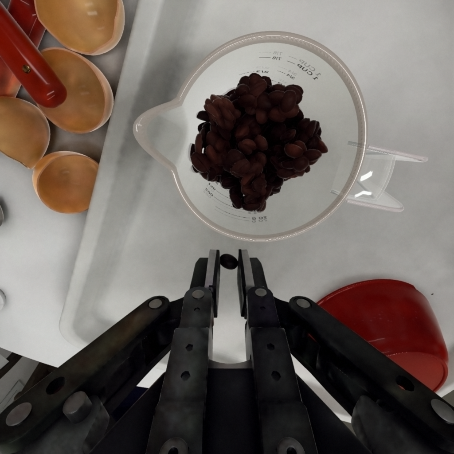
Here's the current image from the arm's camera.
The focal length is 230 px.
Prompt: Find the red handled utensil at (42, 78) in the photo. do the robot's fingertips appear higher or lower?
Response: lower

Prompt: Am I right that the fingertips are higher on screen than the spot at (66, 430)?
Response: yes

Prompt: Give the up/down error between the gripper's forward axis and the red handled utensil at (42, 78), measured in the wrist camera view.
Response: up 4 inches

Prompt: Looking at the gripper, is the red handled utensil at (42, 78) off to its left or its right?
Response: left

